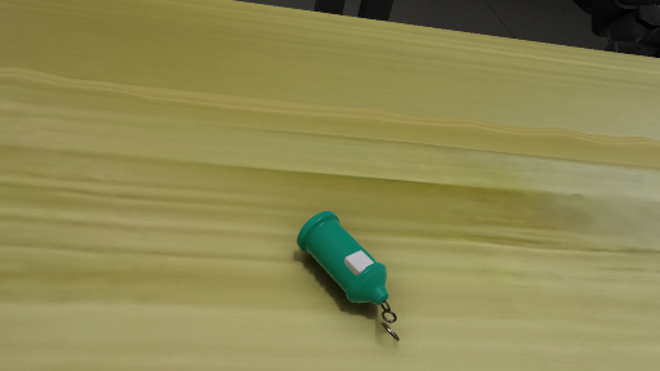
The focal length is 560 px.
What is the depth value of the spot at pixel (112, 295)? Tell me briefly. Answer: Roughly 190 mm.
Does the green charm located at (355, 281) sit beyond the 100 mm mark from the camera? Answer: Yep
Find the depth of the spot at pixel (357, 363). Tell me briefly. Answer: It's about 187 mm away.
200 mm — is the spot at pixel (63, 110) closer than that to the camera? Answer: Nope
